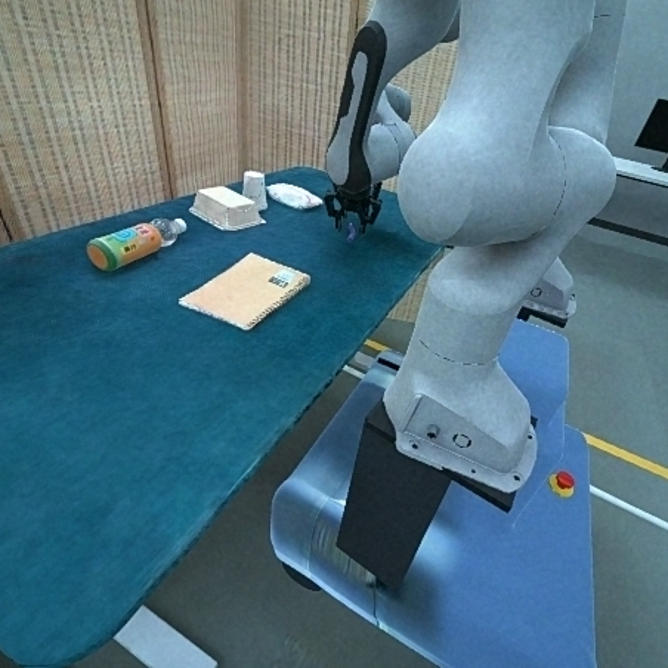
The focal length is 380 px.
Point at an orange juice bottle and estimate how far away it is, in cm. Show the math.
Pixel: (133, 241)
Edge pixels: (90, 259), (180, 229)
Apparent size = √((180 - 90)² + (259 - 229)²) = 95 px
Actual size ≈ 18.1 cm
Distance from the camera = focal length × actual size / apparent size = 380 × 18.1 / 95 = 72.4 cm
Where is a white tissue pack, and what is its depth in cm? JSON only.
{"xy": [284, 197], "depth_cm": 116.2}
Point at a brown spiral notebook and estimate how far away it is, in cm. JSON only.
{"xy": [223, 296], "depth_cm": 71.6}
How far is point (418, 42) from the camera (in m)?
0.53
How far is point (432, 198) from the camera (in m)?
0.31
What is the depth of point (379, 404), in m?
0.57
